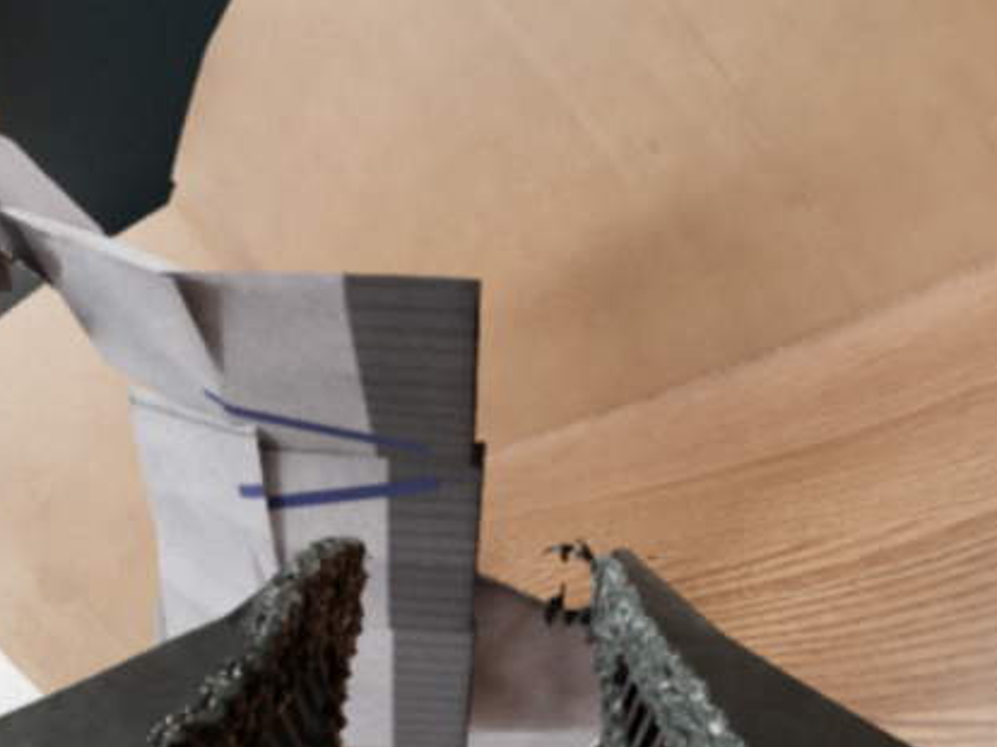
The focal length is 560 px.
- find the forward offset of the spot at pixel (680, 456) from the fingertips along the gripper's pointing direction
Round it.
- 34cm in the pointing direction.
- Given the gripper's current pointing direction, how far ahead of the fingertips is the spot at pixel (576, 709)? Round it.
- 9cm ahead.
- Is the spot at pixel (680, 456) on the left or right of the gripper as seen in the photo?
- Confirmed: right.
- So is the spot at pixel (576, 709) left of the fingers, or right of them?
- Going by the photo, right.
- Using the camera on my hand, how far up or down is the spot at pixel (576, 709) from where I point? Round it.
- Jog 20cm down.
